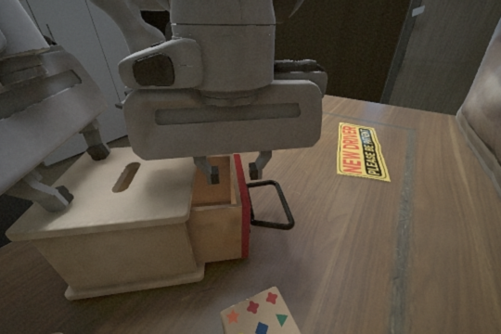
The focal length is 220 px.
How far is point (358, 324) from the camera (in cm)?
23.2
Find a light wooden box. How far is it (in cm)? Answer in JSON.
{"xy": [141, 221], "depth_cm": 20.1}
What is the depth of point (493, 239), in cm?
32.3
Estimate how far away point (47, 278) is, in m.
0.269
